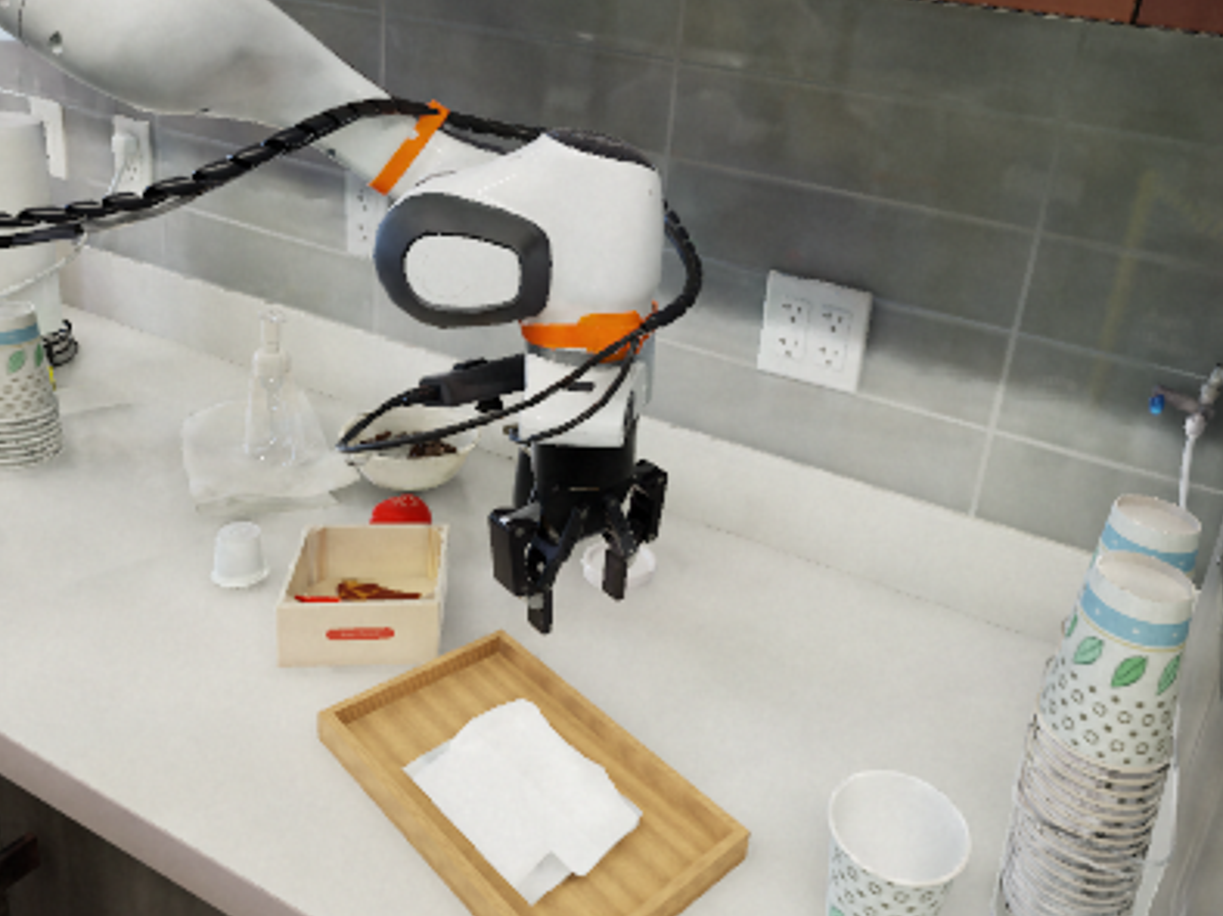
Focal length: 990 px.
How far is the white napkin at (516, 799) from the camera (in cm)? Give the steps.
Actual size ~ 10.2 cm
Endpoints: (471, 842), (572, 748)
Apparent size = sqrt((572 - 471)**2 + (842 - 748)**2) = 138 px
Distance from the camera = focal length * actual size / apparent size = 990 * 10.2 / 138 = 73.2 cm
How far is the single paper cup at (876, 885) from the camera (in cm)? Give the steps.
Actual size ~ 7.4 cm
Endpoints: (829, 884), (949, 888)
Apparent size = sqrt((949 - 829)**2 + (888 - 884)**2) = 120 px
Distance from the camera = focal length * actual size / apparent size = 990 * 7.4 / 120 = 61.0 cm
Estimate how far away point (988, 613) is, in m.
1.039
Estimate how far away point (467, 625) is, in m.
0.927
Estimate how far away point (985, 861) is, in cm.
74.0
